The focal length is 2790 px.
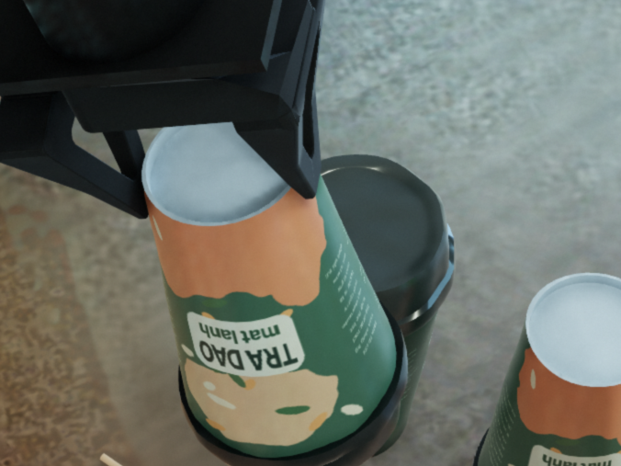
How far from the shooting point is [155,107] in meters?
0.86

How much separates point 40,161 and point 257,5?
0.306 ft

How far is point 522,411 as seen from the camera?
3.794 ft

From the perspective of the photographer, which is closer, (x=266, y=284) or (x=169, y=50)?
(x=169, y=50)

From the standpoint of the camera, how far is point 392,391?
1.01m

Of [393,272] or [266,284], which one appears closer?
[266,284]

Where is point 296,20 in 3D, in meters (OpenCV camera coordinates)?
(-0.004, -0.066, 0.870)

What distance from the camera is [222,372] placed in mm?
974

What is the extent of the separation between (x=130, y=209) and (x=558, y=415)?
0.27 m

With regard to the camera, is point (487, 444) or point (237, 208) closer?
point (237, 208)

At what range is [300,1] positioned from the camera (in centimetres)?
87.5

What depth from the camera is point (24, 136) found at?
886mm

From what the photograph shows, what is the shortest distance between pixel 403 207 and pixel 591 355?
4.04 inches

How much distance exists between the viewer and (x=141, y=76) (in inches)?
33.37

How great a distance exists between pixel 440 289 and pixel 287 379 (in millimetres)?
209

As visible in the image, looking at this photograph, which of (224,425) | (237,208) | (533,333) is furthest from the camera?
(533,333)

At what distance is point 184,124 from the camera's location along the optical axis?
2.834 ft

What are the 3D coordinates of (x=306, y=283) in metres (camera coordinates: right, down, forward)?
(-0.001, 0.017, 0.947)

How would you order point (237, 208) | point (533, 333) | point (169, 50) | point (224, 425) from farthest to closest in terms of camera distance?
1. point (533, 333)
2. point (224, 425)
3. point (237, 208)
4. point (169, 50)

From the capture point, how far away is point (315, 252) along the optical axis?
0.94 meters

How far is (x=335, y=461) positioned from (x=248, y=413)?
0.143 feet

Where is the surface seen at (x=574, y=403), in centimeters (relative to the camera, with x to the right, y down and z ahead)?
(10.7, 6.9, 112.9)

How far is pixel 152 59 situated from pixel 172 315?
155mm
